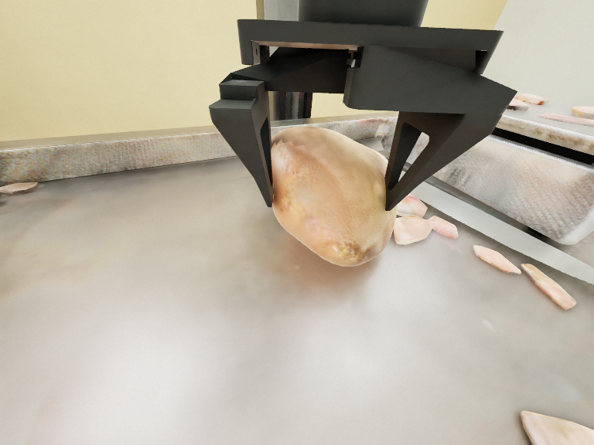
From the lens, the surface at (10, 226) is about 21 cm away.
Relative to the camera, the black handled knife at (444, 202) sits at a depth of 27 cm.
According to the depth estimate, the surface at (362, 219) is 14 cm from the camera.
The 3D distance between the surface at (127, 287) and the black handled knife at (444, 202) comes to 35 cm.
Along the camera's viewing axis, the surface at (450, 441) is 11 cm out.
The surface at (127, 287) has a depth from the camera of 17 cm.
